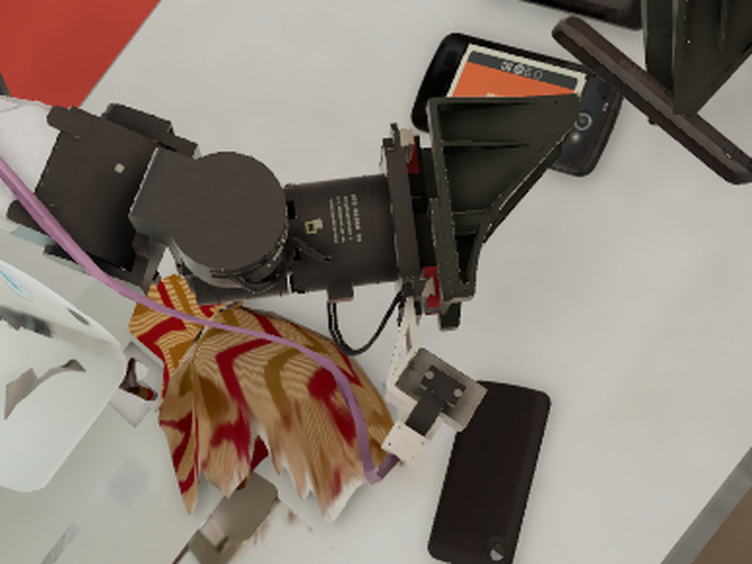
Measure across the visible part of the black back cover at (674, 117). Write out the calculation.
True size ~ 13.6 cm
Opposite edges: (558, 21), (751, 180)
Size in the image = sqrt((751 - 558)**2 + (180 - 21)**2) = 250 px
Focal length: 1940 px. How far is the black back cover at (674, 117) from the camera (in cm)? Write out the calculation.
Distance from the camera = focal length * true size / size in the image = 1940 * 13.6 / 250 = 105.5 cm
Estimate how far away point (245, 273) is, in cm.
92.5
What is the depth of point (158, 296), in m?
1.26
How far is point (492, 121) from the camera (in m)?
0.98
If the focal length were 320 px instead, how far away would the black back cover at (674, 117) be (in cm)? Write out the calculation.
Distance from the camera = focal length * true size / size in the image = 320 * 13.6 / 250 = 17.4 cm
